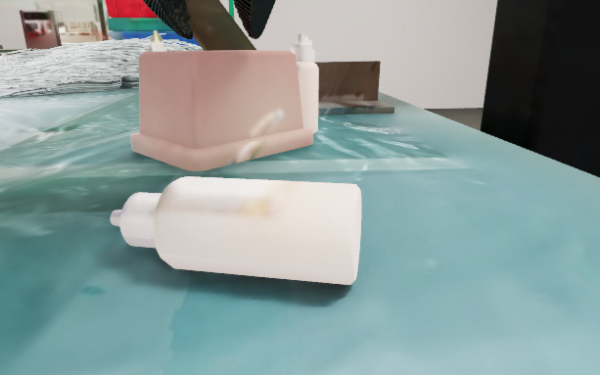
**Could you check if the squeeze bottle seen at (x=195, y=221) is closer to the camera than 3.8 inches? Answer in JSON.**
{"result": false}

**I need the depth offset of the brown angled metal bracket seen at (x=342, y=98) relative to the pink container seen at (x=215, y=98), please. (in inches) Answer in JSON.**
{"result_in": 12.0}

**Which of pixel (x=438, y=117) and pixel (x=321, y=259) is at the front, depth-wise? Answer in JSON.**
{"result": "pixel (x=321, y=259)"}

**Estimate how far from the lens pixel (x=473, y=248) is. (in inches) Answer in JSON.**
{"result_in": 7.7}

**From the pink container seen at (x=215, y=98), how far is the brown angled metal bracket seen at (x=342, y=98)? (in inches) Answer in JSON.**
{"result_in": 13.3}

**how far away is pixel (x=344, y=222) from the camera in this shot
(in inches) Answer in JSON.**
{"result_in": 5.8}

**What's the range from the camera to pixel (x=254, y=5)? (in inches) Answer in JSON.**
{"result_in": 11.7}

